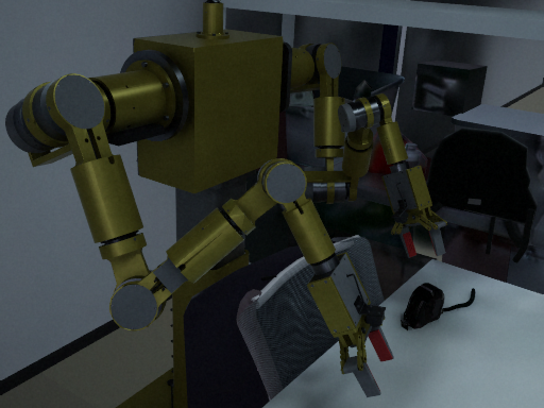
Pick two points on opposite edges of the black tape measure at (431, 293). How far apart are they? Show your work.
Physical size ~ 8.2 cm
Endpoints: (426, 282), (441, 314)
Apparent size = sqrt((441 - 426)**2 + (314 - 282)**2) = 35 px
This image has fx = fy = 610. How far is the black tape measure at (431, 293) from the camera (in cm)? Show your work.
Distance from the camera = focal length * physical size / apparent size = 610 * 8.2 / 35 = 142.9 cm
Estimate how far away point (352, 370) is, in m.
0.89
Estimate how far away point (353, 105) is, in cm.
132.4
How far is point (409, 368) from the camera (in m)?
1.19
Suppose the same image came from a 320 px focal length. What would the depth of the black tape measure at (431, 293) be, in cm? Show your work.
Distance from the camera = focal length * physical size / apparent size = 320 * 8.2 / 35 = 75.0 cm
